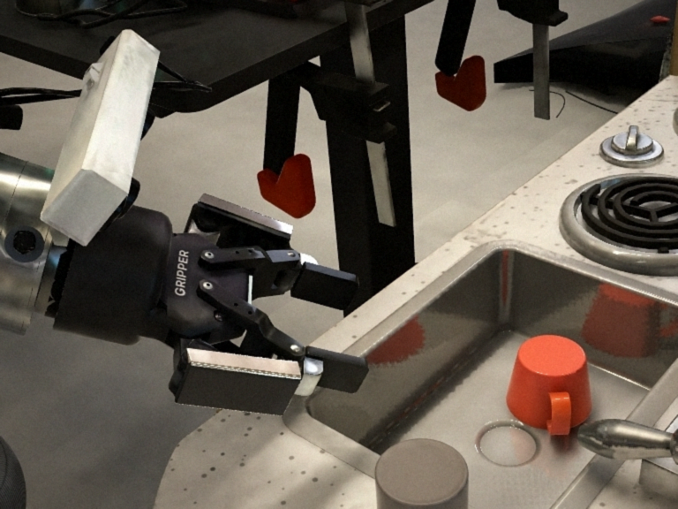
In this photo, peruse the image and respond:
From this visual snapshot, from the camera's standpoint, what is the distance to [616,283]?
0.652 meters

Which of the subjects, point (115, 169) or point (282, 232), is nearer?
point (115, 169)

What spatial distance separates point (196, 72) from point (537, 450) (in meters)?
0.342

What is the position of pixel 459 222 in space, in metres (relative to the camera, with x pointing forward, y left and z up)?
(1.827, -0.232, 0.062)

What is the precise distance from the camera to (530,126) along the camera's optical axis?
7.091 ft

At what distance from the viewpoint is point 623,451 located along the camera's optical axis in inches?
18.92

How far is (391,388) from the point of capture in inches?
25.06

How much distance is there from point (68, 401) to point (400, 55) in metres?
0.839

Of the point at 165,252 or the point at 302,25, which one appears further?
the point at 302,25

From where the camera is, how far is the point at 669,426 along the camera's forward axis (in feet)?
1.672

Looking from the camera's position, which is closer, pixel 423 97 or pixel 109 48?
pixel 109 48

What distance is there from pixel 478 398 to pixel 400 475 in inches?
9.44

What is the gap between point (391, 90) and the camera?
35.89 inches

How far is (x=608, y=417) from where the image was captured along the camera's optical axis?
2.099 feet

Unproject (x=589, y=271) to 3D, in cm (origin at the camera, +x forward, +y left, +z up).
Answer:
(66.6, -17.6, -1.2)

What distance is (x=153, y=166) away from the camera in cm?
212.4

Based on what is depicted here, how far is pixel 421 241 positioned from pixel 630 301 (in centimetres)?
113.1

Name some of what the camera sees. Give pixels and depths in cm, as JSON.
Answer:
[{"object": "tap lever", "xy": [603, 441], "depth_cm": 48.7}, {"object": "stove knob", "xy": [639, 146], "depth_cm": 80.0}, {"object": "orange cup", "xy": [549, 386], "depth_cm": 61.9}]
